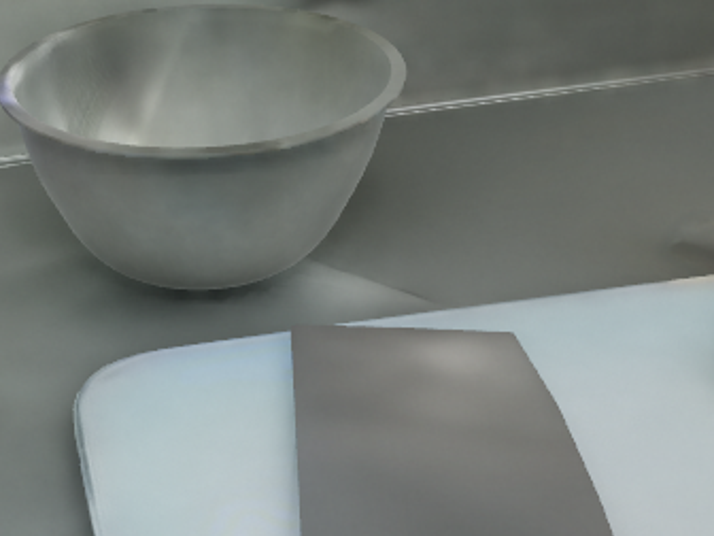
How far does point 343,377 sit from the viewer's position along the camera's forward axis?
1.512 feet

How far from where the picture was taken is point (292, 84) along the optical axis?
0.619 metres

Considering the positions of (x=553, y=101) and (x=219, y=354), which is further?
(x=553, y=101)

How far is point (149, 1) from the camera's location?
648 millimetres

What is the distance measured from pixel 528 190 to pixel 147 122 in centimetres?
18.0

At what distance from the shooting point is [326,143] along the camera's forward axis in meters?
0.502

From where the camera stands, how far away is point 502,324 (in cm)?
50.6

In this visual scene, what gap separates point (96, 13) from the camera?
2.106ft

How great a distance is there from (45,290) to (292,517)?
0.189m

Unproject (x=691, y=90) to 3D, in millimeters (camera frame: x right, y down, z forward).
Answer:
(182, -97, 752)

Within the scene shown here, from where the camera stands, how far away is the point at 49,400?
0.474 metres

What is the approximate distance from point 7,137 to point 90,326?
0.571 feet

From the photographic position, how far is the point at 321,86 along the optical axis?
610mm

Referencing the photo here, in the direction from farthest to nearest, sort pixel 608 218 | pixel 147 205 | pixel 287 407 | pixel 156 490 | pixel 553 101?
pixel 553 101
pixel 608 218
pixel 147 205
pixel 287 407
pixel 156 490

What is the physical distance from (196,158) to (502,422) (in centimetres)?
14.1

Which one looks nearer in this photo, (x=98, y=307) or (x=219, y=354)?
(x=219, y=354)

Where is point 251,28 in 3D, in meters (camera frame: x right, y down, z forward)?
(-0.049, -0.111, 0.620)
